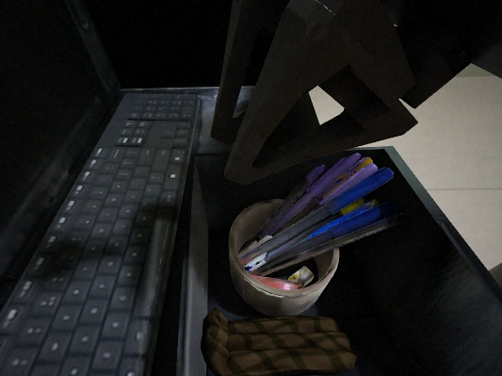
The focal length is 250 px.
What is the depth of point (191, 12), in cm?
40.0
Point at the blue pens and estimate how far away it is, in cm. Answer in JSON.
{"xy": [388, 212], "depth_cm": 17.8}
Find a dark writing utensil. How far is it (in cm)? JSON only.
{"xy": [360, 235], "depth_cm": 18.1}
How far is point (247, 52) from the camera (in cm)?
11.7
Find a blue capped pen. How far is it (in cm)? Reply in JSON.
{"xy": [342, 203], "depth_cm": 18.6}
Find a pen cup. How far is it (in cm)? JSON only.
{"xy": [328, 263], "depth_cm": 20.1}
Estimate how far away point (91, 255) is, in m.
0.237
